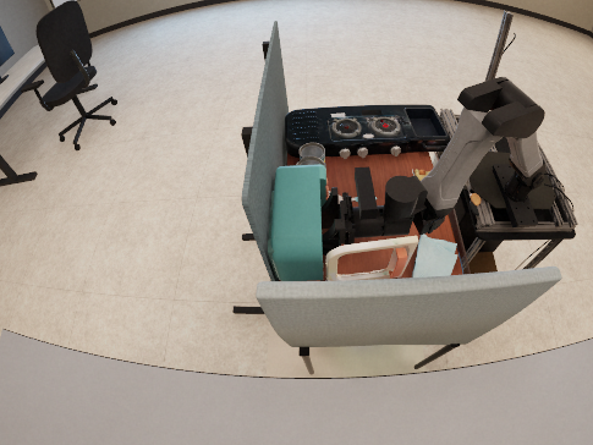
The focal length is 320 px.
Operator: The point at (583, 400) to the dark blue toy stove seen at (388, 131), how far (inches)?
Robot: 32.6 inches
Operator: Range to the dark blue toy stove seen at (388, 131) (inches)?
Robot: 32.6 inches
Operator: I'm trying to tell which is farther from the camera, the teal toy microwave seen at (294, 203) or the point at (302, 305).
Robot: The teal toy microwave seen at (294, 203)
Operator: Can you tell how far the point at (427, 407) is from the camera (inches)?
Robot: 18.1 inches
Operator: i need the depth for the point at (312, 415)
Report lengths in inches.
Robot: 18.8 inches
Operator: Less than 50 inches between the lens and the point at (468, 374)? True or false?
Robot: True
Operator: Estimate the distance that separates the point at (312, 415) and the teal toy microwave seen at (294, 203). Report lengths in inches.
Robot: 14.9 inches
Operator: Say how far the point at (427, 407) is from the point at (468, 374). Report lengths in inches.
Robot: 4.0 inches
